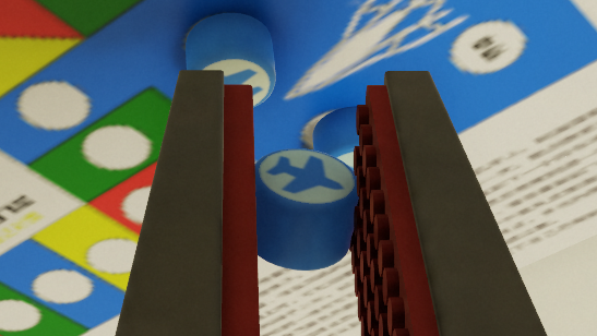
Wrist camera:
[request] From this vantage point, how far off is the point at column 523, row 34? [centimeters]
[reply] Roughly 17.5 cm from the viewpoint.
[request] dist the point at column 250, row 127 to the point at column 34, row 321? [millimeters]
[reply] Close to 114 mm.
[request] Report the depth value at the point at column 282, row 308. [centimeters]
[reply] About 22.4 cm.
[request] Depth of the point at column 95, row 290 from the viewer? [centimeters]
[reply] It's 21.5 cm away.
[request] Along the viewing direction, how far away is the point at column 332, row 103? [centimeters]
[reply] Close to 18.2 cm.
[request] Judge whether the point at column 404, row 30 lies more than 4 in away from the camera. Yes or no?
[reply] yes
